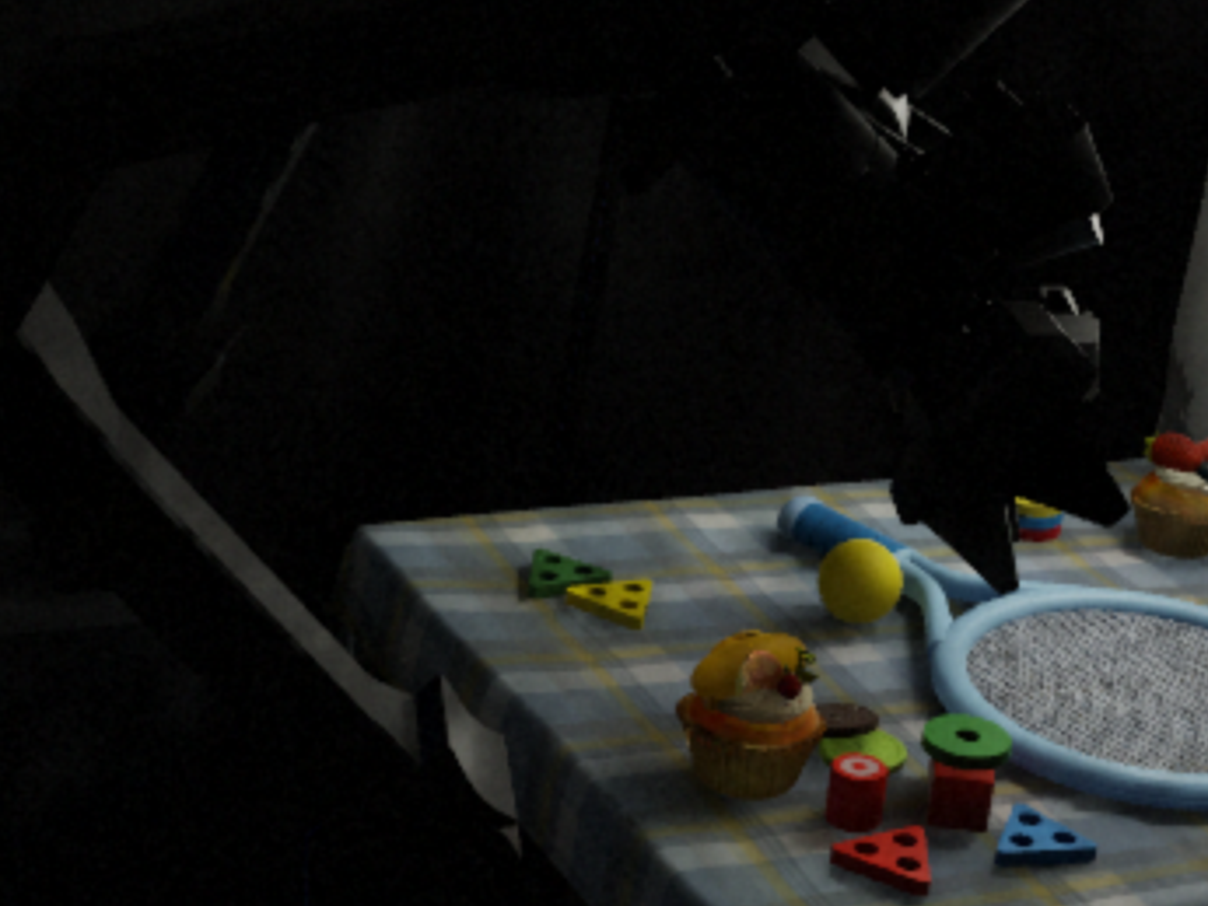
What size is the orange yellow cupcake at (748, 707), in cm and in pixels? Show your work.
Physical size ≈ 8.0 cm
Endpoints: (737, 633), (763, 797)
Size in pixels = √((763 - 737)² + (797 - 633)²) = 166 px
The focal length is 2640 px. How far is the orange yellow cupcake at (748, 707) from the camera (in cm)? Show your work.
Depth = focal length · physical size / size in pixels = 2640 · 8.0 / 166 = 127.2 cm
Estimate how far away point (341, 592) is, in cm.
153.2
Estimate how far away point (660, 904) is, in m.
1.217
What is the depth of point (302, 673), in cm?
93.3
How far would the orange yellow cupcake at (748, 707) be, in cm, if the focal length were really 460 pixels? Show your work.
Depth = focal length · physical size / size in pixels = 460 · 8.0 / 166 = 22.2 cm
